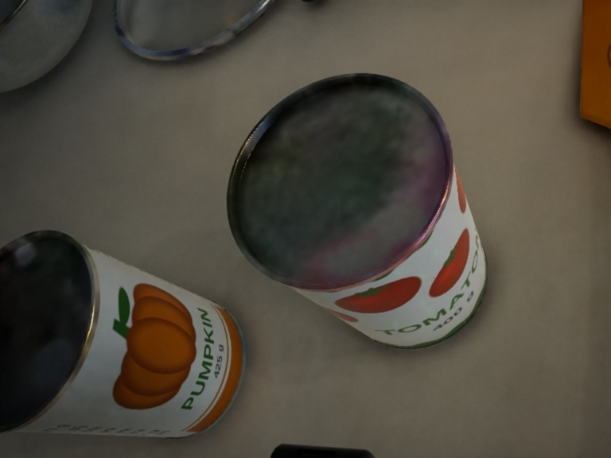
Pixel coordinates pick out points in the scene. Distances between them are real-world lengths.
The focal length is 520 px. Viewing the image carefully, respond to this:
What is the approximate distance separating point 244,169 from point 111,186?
0.714 ft

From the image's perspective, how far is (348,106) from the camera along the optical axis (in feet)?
0.57

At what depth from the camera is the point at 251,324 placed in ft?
0.93

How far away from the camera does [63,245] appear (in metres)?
0.21

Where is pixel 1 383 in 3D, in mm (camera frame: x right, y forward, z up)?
(-112, 192, -57)

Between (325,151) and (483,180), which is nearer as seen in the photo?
(325,151)

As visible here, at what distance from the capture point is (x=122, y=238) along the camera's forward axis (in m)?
0.34

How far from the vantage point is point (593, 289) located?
22.2 centimetres

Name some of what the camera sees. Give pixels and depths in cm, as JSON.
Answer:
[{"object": "tin can", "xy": [387, 236], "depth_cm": 15.2}, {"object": "pumpkin container", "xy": [154, 367], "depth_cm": 21.2}]

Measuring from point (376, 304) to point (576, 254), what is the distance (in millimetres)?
113

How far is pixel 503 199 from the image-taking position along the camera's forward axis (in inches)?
9.90

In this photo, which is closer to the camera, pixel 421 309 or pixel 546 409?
pixel 421 309

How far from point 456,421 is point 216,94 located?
0.26 m

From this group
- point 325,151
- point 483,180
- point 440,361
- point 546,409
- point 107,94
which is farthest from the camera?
point 107,94

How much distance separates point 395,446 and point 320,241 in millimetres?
121

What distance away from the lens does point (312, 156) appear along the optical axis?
17.3 centimetres

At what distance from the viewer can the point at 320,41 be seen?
0.34m

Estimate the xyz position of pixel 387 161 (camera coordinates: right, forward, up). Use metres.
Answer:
(0.025, 0.161, 0.021)
